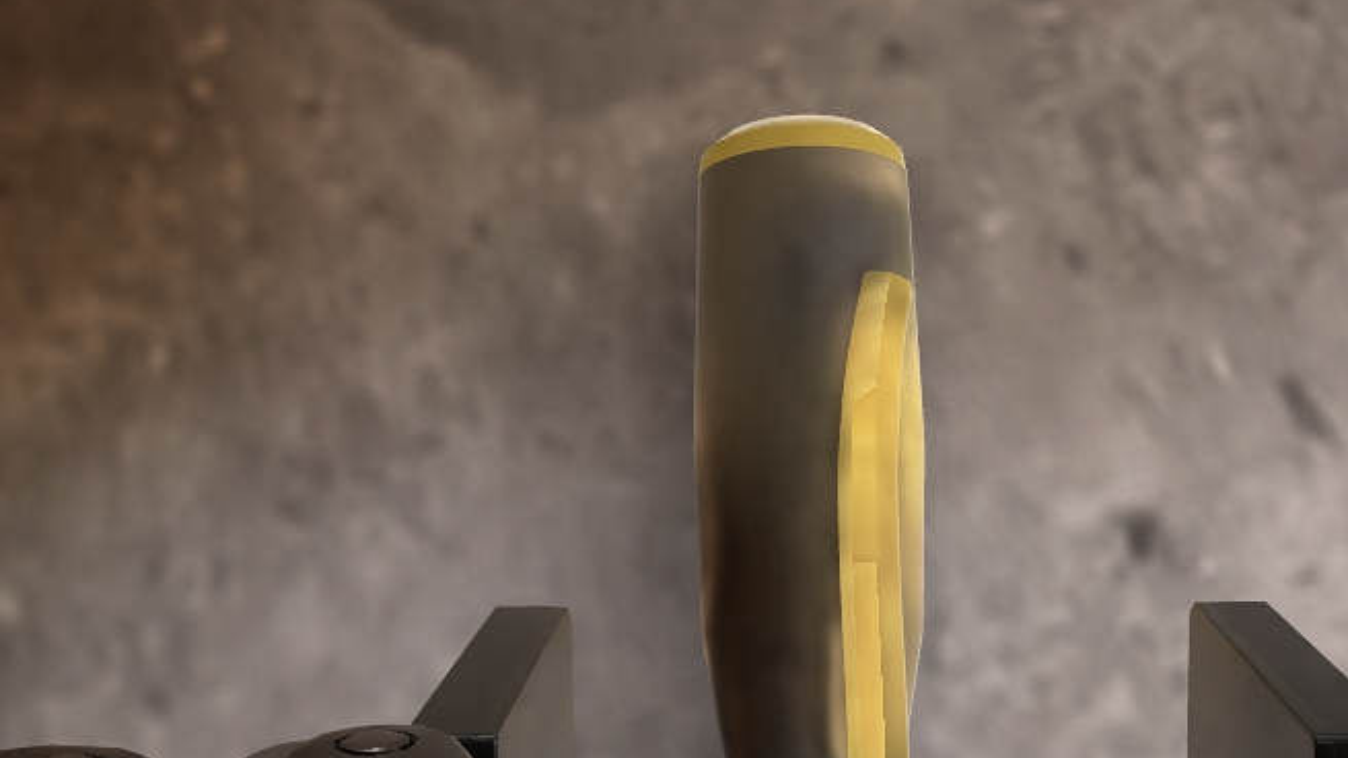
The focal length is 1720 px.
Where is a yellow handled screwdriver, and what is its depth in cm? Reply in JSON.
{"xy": [848, 433], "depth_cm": 21.3}
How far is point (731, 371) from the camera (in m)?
0.220
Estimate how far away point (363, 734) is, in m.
0.111
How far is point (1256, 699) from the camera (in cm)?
13.3
